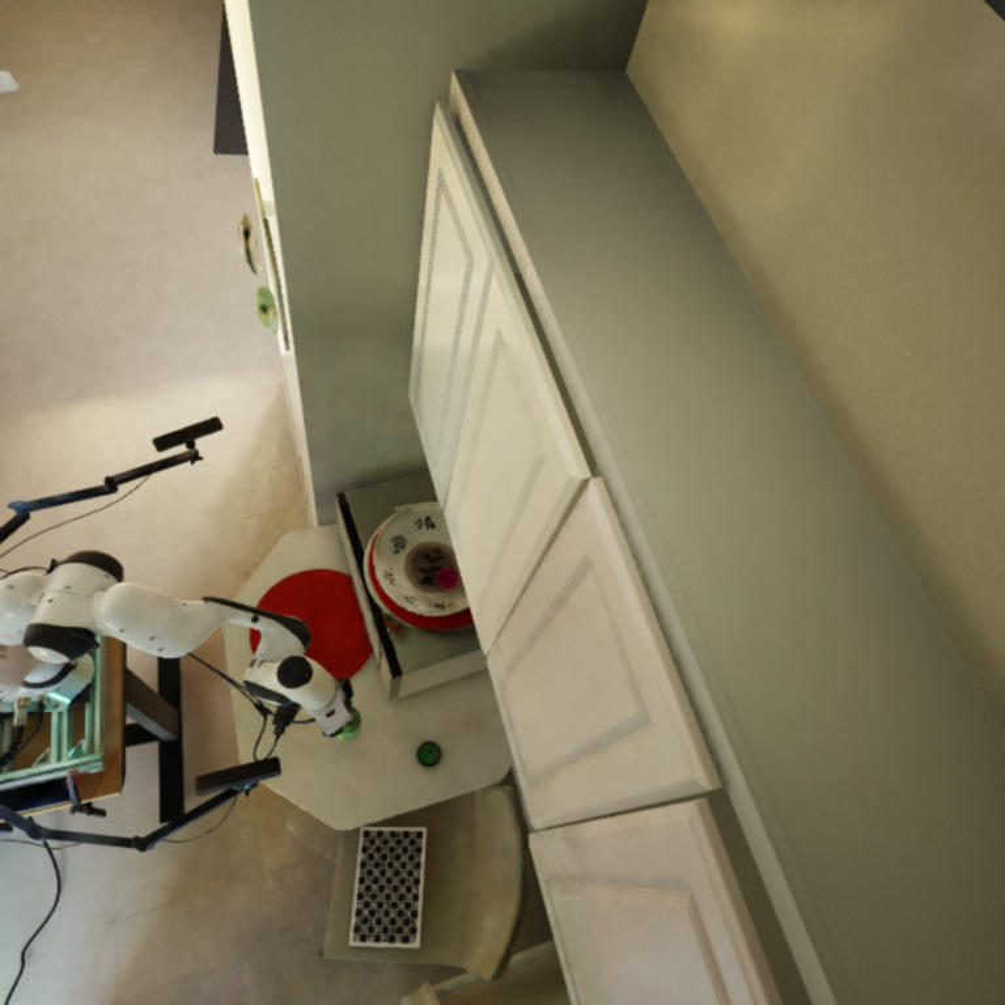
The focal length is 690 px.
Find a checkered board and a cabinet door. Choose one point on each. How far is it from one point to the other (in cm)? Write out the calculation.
Checkered board: at (385, 876), depth ≈ 197.8 cm
Cabinet door: at (594, 626), depth ≈ 80.9 cm
Difference across the image ≈ 103.3 cm
Depth difference = 197.8 - 80.9 = 116.9 cm
Distance = √(difference across the image² + depth difference²) = √(103.3² + 116.9²) = 156.0 cm
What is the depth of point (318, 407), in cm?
166.4
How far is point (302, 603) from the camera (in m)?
2.082
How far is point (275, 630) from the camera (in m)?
1.455
